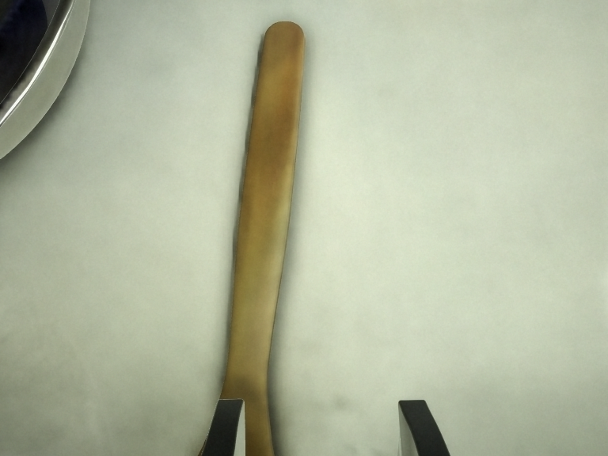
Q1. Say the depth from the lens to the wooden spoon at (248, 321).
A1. 259mm.

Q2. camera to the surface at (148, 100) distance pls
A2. 303mm.

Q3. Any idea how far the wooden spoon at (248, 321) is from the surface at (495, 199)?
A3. 128mm.

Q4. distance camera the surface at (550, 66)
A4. 266mm.

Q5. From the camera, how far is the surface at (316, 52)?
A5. 290mm.

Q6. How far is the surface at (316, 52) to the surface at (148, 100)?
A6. 94mm.

